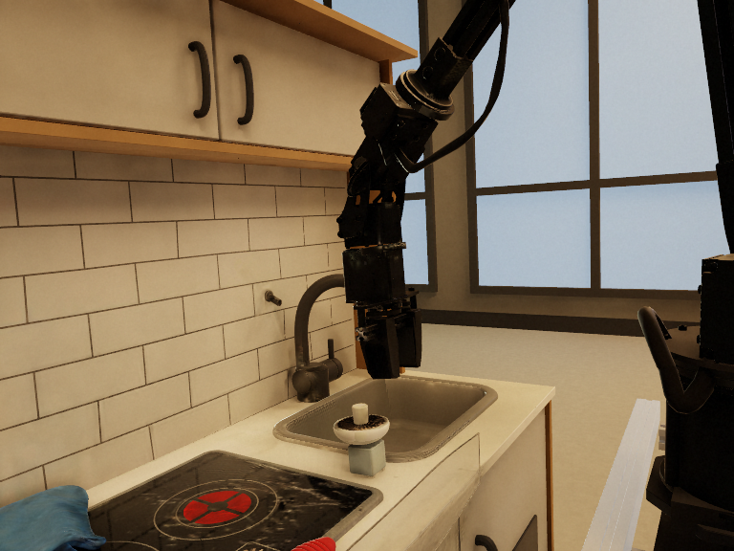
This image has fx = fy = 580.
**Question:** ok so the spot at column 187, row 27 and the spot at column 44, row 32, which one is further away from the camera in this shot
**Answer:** the spot at column 187, row 27

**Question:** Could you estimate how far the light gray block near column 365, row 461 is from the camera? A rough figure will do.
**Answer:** 48 cm

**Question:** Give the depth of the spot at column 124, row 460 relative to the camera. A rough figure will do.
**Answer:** 52 cm

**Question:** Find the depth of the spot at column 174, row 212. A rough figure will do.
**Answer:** 56 cm

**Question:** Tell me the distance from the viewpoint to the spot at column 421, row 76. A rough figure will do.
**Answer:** 41 cm

